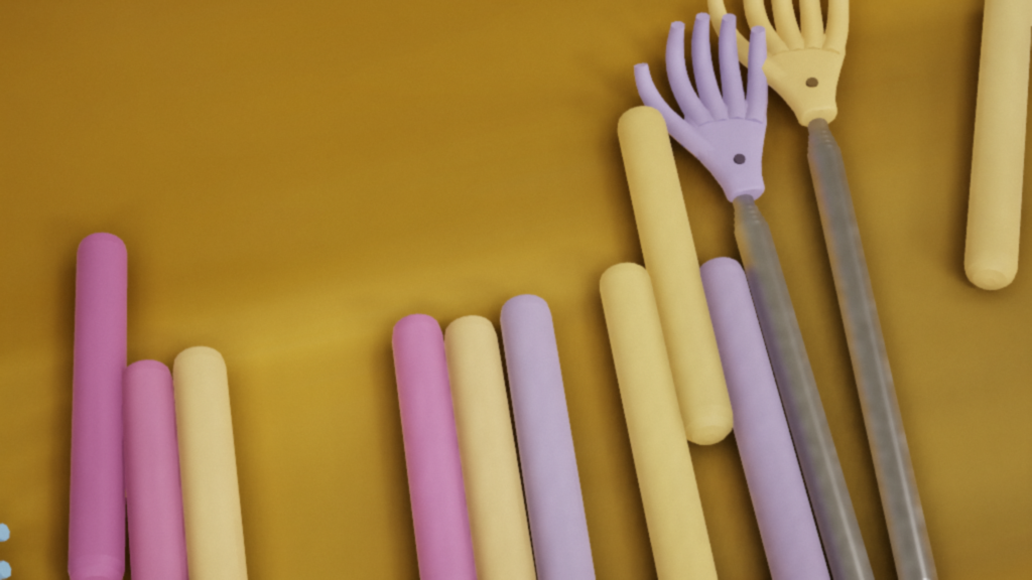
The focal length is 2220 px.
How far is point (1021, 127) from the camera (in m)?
0.59
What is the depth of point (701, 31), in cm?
60.7
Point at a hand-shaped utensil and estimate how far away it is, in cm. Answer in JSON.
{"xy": [801, 56], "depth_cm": 60.7}
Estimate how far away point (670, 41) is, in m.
0.61
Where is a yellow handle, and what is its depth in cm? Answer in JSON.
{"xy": [683, 281], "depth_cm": 55.6}
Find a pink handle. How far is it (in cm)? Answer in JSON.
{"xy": [101, 299], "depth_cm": 55.3}
